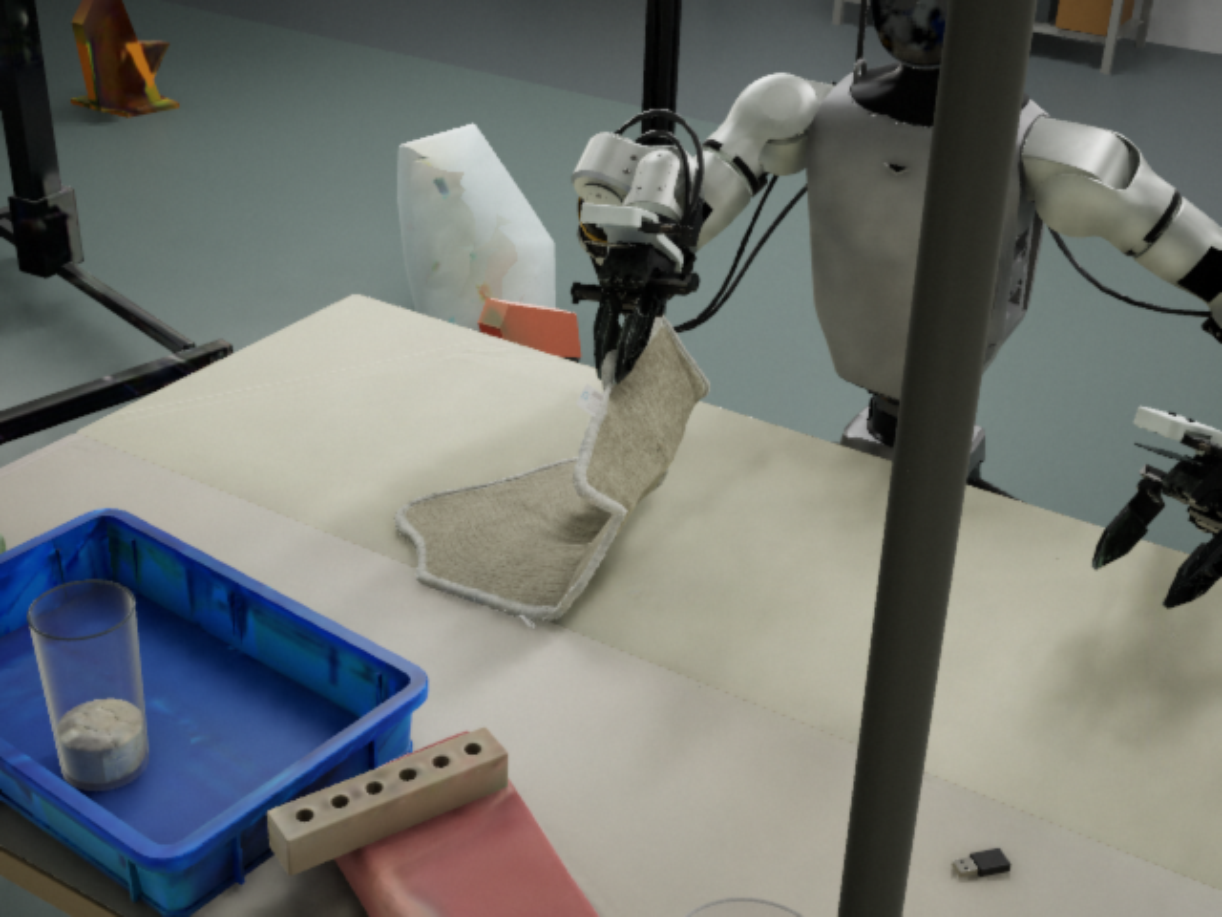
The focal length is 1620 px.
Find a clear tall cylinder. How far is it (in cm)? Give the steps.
Pixel: (90, 669)
Opposite edges: (78, 581), (97, 790)
Apparent size = √((97 − 78)² + (790 − 581)²) = 210 px
Actual size ≈ 14.2 cm
Distance = focal length × actual size / apparent size = 1620 × 14.2 / 210 = 109.5 cm
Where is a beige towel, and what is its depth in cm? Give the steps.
Pixel: (503, 562)
Opposite edges: (441, 592), (709, 390)
Apparent size = √((709 − 441)² + (592 − 390)²) = 336 px
Actual size ≈ 28.0 cm
Distance = focal length × actual size / apparent size = 1620 × 28.0 / 336 = 135.0 cm
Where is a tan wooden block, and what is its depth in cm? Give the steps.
Pixel: (371, 799)
Opposite edges: (271, 846), (507, 752)
Apparent size = √((507 − 271)² + (846 − 752)²) = 254 px
Actual size ≈ 15.7 cm
Distance = focal length × actual size / apparent size = 1620 × 15.7 / 254 = 100.1 cm
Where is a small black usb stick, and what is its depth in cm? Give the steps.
Pixel: (982, 858)
Opposite edges: (954, 869), (1008, 858)
Apparent size = √((1008 − 954)² + (869 − 858)²) = 55 px
Actual size ≈ 3.7 cm
Distance = focal length × actual size / apparent size = 1620 × 3.7 / 55 = 109.0 cm
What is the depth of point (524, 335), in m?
3.192
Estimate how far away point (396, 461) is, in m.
1.505
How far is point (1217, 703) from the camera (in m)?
1.225
